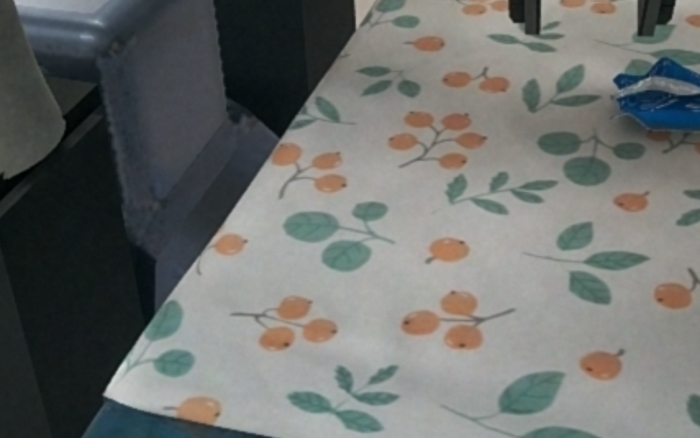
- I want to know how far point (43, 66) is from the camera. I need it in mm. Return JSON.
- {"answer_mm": 1002}
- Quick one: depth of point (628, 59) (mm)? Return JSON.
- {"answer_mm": 949}
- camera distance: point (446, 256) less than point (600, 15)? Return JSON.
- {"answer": true}
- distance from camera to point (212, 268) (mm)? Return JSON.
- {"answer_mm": 753}
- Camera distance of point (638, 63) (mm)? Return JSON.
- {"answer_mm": 944}
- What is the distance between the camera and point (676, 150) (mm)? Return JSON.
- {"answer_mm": 840}
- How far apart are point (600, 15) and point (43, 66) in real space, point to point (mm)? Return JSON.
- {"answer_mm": 436}
